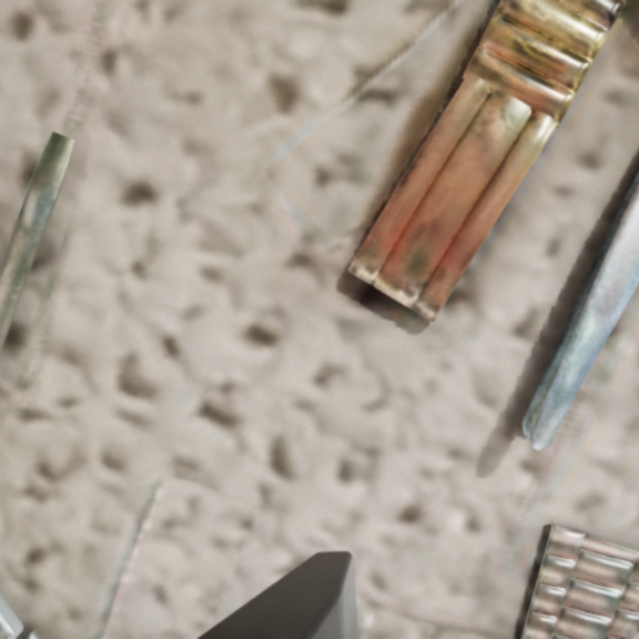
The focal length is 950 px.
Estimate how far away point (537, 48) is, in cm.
14.5
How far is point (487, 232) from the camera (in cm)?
14.9
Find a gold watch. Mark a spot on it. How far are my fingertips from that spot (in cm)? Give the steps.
Where the fingertips would meet: at (500, 591), depth: about 10.8 cm
Gold watch: at (454, 173), depth: about 14.8 cm
Ahead = object depth - fingertip depth = 14.8 - 10.8 = 4.0 cm
Right of the fingertips: about -0.5 cm
Down from the fingertips: about -5.4 cm
Distance = sqrt(ahead^2 + right^2 + down^2) = sqrt(4.0^2 + (-0.5)^2 + (-5.4)^2) = 6.7 cm
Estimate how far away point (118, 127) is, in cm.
15.3
